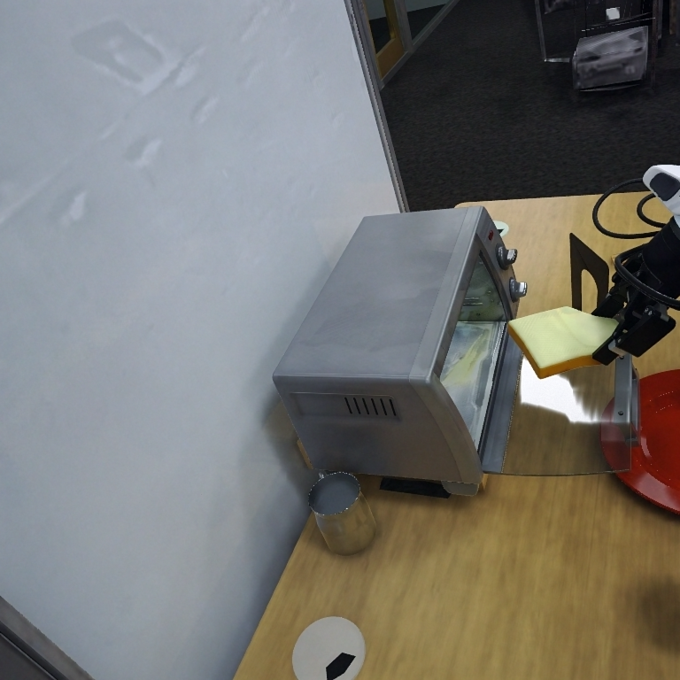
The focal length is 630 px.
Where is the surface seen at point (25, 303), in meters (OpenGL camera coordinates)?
(-0.270, 0.032, -0.537)

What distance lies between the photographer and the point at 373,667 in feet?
2.288

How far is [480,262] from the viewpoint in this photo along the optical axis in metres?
0.911

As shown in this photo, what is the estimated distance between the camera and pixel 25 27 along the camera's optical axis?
0.535 meters

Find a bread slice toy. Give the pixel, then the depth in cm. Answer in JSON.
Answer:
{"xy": [562, 343], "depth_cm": 75.8}

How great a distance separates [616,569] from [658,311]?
297mm

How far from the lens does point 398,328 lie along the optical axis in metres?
0.759

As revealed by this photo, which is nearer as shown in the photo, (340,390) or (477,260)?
(340,390)

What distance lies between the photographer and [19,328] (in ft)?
1.746

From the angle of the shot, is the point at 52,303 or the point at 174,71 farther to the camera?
the point at 174,71

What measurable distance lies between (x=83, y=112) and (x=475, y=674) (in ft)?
2.264

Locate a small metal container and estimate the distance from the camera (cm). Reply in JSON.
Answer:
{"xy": [337, 521], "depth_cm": 77.8}

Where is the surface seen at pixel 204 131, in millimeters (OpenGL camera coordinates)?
(-161, 248, -744)

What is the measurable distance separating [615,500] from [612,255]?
1.802 feet

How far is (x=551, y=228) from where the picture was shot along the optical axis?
1.303 meters

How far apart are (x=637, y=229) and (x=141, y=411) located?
3.310 ft

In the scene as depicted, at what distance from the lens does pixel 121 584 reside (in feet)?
2.085

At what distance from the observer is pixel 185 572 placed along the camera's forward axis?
72.1 centimetres

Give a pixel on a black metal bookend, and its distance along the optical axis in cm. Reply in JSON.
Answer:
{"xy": [599, 268], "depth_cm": 92.7}

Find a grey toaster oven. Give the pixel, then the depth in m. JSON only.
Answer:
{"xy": [388, 364], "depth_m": 0.713}

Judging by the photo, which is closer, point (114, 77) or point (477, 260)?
point (114, 77)
